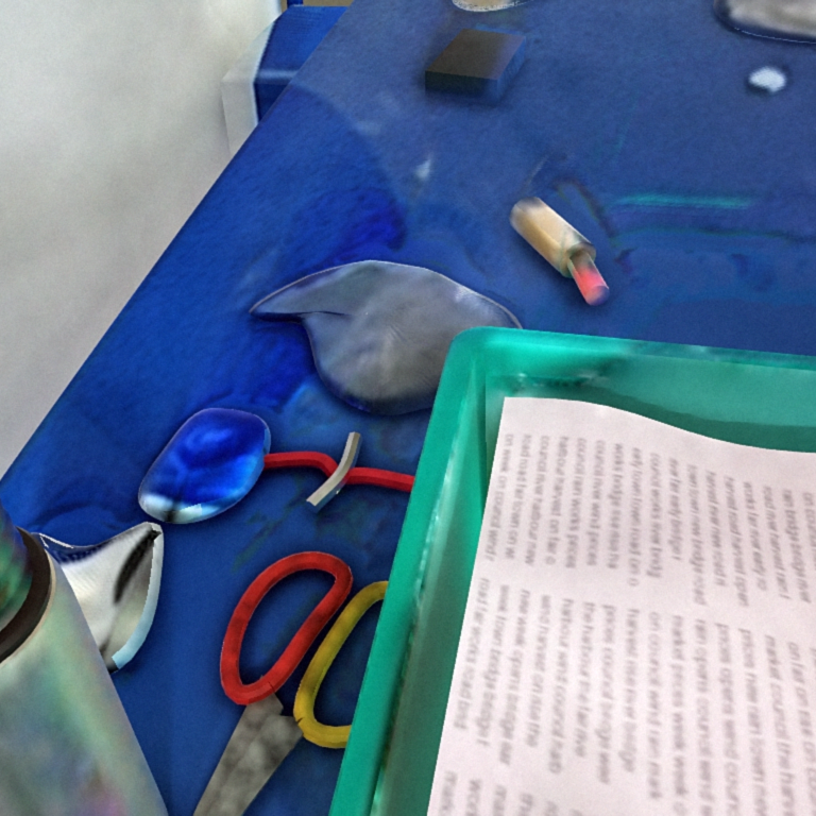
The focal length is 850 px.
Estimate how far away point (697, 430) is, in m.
0.38
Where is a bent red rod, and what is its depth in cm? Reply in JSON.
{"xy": [367, 476], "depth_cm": 52.0}
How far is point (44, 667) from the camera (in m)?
0.25
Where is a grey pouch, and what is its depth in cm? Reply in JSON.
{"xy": [394, 360], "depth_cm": 59.4}
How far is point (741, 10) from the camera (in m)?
1.07
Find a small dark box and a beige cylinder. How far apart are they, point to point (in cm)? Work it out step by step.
Small dark box: at (475, 71), depth: about 94.6 cm
Beige cylinder: at (562, 245), depth: about 66.2 cm
Gap in the image plane: about 24.9 cm
Depth gap = 94.6 - 66.2 = 28.4 cm
Distance = sqrt(gap in the image plane^2 + depth gap^2) = sqrt(24.9^2 + 28.4^2) = 37.8 cm
